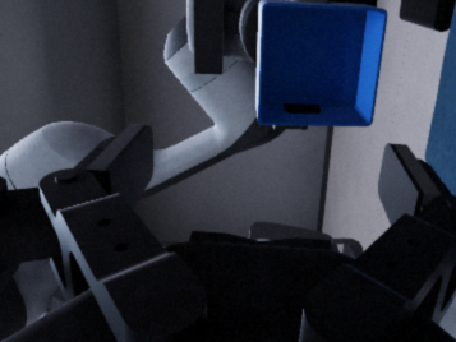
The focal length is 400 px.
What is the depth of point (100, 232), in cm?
7.5
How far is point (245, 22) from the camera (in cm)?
33.3
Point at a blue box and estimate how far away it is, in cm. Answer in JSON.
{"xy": [336, 78], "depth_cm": 24.6}
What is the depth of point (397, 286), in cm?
6.9
